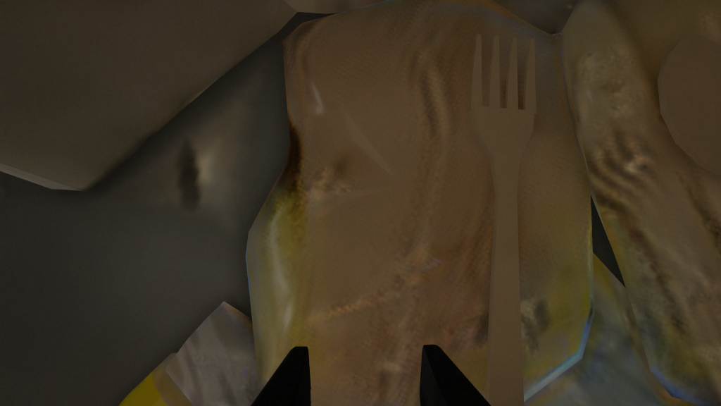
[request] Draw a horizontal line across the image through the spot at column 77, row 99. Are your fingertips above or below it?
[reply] below
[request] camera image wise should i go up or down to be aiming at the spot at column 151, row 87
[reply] up
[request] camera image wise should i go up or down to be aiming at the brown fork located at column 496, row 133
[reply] up
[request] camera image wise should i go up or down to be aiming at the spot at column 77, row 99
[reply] up
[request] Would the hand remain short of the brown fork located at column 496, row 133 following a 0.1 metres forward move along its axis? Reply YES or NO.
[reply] NO
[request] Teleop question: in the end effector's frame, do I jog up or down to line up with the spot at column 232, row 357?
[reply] down
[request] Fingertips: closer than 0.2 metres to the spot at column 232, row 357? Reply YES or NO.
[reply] YES
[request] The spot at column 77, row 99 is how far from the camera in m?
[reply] approximately 0.147 metres
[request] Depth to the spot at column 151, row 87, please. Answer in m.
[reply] approximately 0.169 metres
